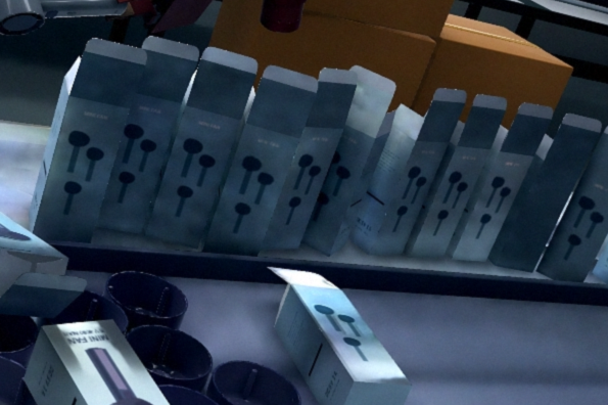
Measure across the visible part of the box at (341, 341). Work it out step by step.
Real span ~ 8.9 cm
Edges: (298, 368), (368, 326)
Apparent span = sqrt((368 - 298)**2 + (368 - 326)**2) = 82 px
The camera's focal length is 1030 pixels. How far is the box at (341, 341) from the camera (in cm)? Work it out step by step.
Distance = focal length * real span / apparent span = 1030 * 8.9 / 82 = 111.8 cm
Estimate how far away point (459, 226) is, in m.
1.510
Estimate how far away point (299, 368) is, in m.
1.119
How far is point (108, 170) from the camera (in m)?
1.164
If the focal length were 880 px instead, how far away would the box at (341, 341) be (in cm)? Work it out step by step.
Distance = focal length * real span / apparent span = 880 * 8.9 / 82 = 95.5 cm
